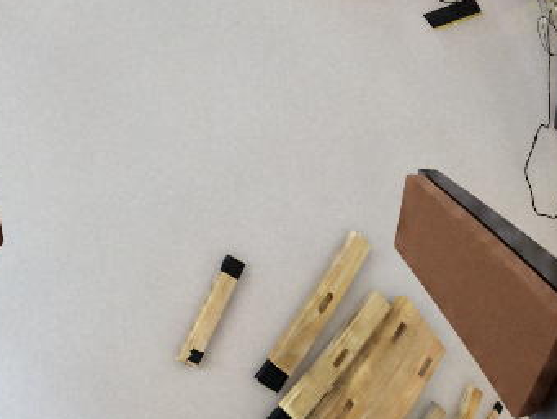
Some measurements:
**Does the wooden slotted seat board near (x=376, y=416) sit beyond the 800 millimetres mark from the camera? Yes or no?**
no

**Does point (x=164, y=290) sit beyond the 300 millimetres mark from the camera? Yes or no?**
yes

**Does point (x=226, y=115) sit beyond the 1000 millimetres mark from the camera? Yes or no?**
no

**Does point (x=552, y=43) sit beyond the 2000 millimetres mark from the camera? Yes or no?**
no

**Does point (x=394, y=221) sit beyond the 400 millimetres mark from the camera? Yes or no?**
yes

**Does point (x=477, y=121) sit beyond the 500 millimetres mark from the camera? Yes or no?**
yes

